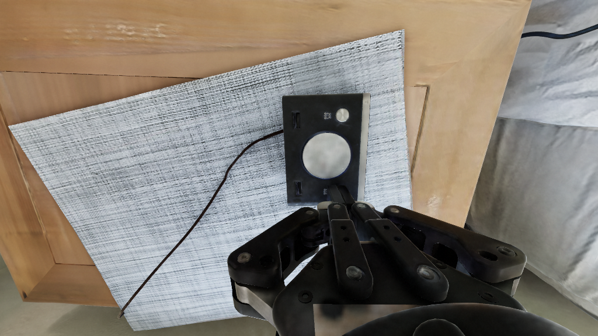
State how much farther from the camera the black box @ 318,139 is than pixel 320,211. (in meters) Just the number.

0.029

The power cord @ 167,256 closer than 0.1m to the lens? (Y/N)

N.

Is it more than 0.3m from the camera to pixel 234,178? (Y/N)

N.

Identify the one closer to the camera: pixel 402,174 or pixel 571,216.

pixel 402,174

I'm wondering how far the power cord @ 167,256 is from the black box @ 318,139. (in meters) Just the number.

0.234

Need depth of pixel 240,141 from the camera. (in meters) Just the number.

0.230

